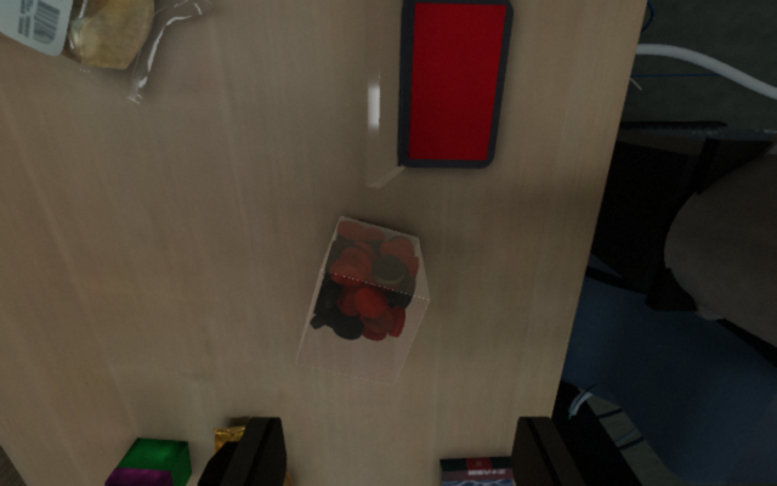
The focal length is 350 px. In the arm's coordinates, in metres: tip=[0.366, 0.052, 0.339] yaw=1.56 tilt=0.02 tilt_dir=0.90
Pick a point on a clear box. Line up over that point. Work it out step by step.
Clear box: pixel (353, 300)
Spot straight below the gripper: (387, 196)
Error right in the image ≈ -0.026 m
Error up in the image ≈ -0.044 m
Image right, in the arm's axes = (cos(yaw), sin(yaw)) = (cos(1.56), sin(1.56)) = (0.011, 1.000)
Image up, in the arm's axes = (-sin(yaw), cos(yaw)) = (-1.000, 0.011)
Move = error right * image right + error up * image up = -0.026 * (0.011, 1.000) + (-0.044) * (-1.000, 0.011) = (0.044, -0.026) m
Goal = tip + move = (0.366, 0.052) + (0.044, -0.026) = (0.410, 0.026) m
Distance to move = sqrt(0.044^2 + (-0.026)^2) = 0.051 m
Lined up before moving (within 0.02 m)? 0.051 >= 0.02, so no
